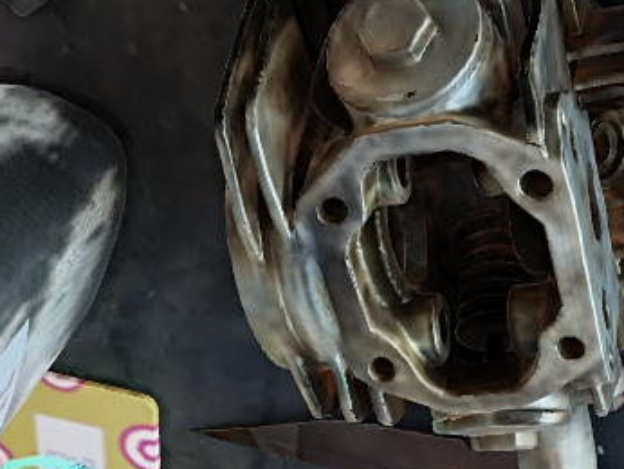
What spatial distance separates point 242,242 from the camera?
27.7 centimetres

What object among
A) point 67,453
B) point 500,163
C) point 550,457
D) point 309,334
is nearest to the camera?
point 500,163

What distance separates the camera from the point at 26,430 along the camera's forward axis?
47.0cm

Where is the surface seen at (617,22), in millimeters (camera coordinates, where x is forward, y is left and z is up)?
(297, -81, 57)

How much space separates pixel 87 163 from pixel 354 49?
0.430 ft

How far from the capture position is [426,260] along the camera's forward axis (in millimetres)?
315

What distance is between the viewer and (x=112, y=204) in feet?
1.240

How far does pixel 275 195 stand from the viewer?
270 millimetres

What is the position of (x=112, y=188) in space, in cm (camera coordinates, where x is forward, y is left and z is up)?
(37.5, 6.5, 1.5)

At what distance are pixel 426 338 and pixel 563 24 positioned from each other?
94 mm

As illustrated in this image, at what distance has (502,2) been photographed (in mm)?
257

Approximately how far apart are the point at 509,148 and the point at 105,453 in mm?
275

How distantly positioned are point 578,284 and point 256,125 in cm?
8.4

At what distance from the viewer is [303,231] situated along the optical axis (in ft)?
0.894

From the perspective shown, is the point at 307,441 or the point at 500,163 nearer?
the point at 500,163

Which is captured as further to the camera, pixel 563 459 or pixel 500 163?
pixel 563 459

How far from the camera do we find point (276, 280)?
0.279 meters

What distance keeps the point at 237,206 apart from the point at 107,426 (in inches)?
8.34

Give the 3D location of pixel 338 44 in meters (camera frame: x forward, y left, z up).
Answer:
(0.266, -0.006, 0.045)

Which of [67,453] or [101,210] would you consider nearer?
[101,210]

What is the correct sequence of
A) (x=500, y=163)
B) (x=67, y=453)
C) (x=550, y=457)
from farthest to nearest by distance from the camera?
1. (x=67, y=453)
2. (x=550, y=457)
3. (x=500, y=163)

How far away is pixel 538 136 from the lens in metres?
0.247

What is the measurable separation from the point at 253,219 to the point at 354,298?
0.032 metres
